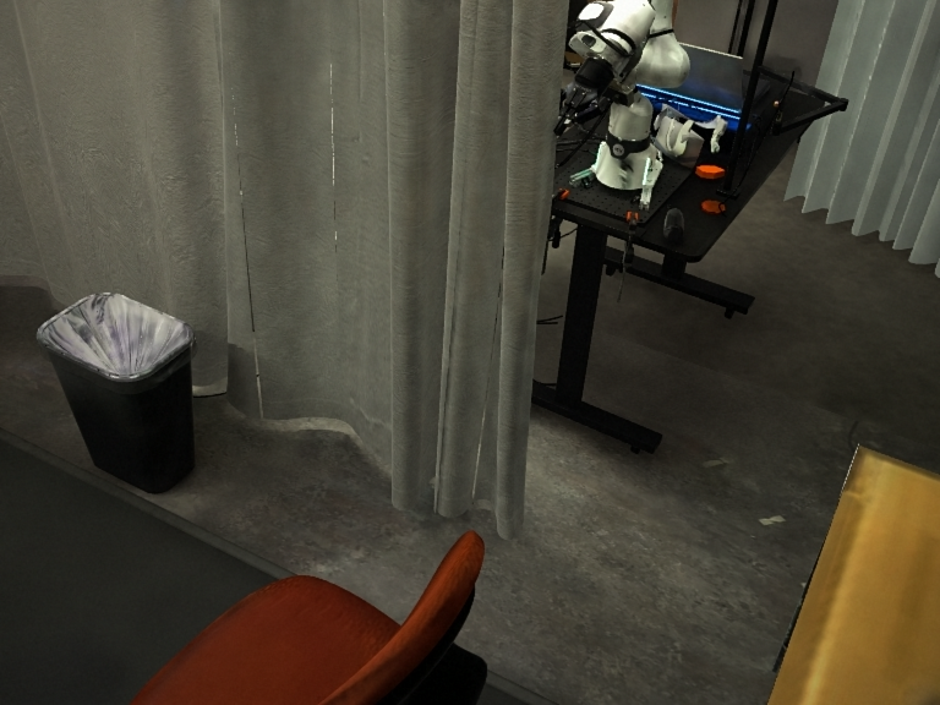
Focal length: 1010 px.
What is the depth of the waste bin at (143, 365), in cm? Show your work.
Real size ≈ 60.3 cm
Opposite edges: (93, 293), (182, 478)
Size in pixels = sqrt((182 - 93)^2 + (478 - 293)^2) = 205 px
Distance = focal length * real size / size in pixels = 1010 * 60.3 / 205 = 297.1 cm
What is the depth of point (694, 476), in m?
3.170
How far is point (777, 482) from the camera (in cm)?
316.6
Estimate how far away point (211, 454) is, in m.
3.141
